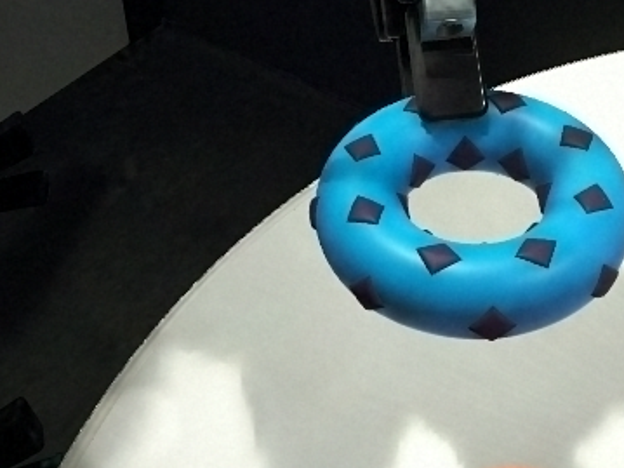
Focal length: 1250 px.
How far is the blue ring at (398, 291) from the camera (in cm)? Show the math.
True size ≈ 9.3 cm
Opposite edges: (328, 157), (618, 269)
Size in pixels = √((618 - 328)² + (269 - 157)²) = 311 px
Depth = focal length × true size / size in pixels = 1250 × 9.3 / 311 = 37.4 cm
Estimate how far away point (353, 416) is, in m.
0.574
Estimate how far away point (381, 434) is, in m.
0.566
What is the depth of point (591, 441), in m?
0.566
